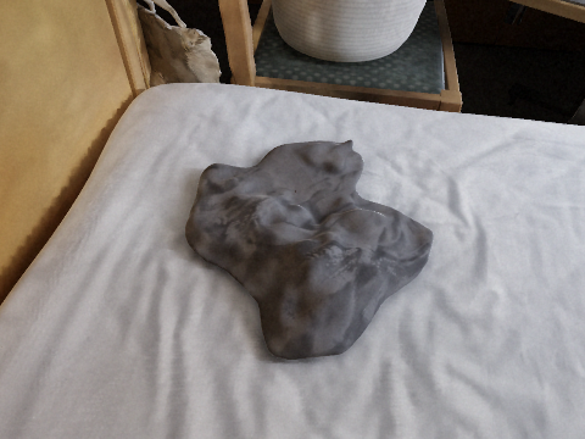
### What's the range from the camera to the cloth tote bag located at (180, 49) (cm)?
76.2 cm.

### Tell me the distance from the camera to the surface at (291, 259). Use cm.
46.9 cm.

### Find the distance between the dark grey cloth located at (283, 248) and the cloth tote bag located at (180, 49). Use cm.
47.8 cm.

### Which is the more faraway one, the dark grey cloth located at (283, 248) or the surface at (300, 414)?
The dark grey cloth located at (283, 248).

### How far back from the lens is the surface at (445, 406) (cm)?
41.5 cm.

